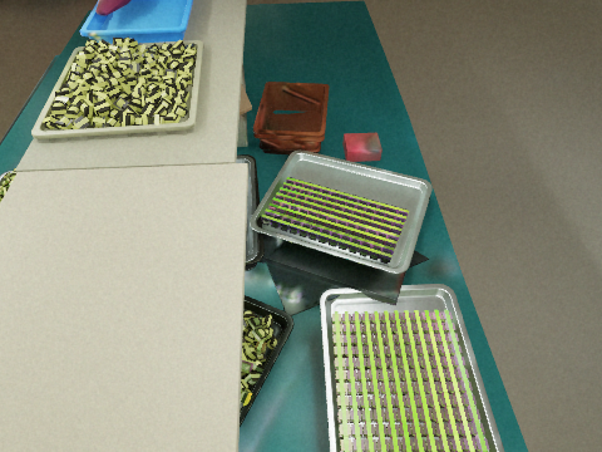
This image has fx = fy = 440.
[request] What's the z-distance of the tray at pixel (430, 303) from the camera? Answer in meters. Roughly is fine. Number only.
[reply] 0.95
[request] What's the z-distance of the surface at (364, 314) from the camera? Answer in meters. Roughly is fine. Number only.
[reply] 0.92
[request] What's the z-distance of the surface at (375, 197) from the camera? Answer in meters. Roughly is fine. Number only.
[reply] 1.12
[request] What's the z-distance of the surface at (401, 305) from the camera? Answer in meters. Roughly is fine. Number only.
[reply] 0.95
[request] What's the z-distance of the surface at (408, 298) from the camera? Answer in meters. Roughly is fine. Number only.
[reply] 0.96
